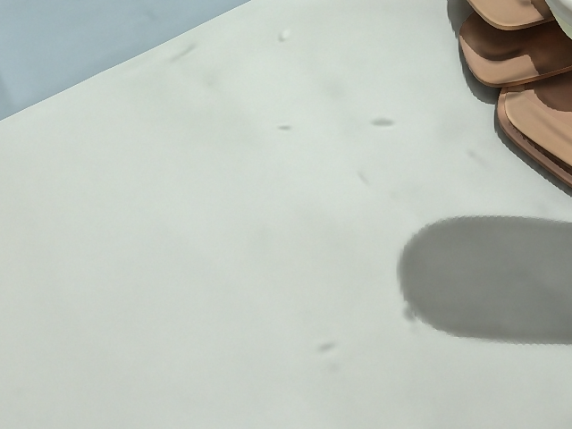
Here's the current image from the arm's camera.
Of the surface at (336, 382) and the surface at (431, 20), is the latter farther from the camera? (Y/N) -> Y
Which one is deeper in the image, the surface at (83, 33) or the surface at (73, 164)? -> the surface at (83, 33)
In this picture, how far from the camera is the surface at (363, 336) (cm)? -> 26.2 centimeters
